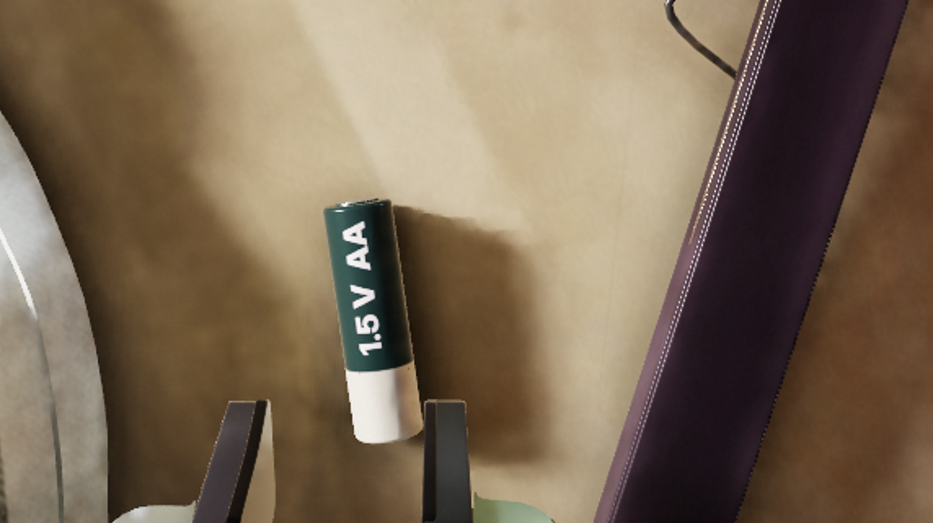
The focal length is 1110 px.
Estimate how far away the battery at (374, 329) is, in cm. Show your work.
Real size ≈ 5.0 cm
Edge pixels: (356, 198), (390, 442)
Size in the image = sqrt((390 - 356)^2 + (442 - 198)^2) = 246 px
Distance from the camera = focal length * real size / size in the image = 1110 * 5.0 / 246 = 22.6 cm
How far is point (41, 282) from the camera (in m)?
0.205
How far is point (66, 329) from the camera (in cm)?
20.7
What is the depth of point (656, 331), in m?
0.231
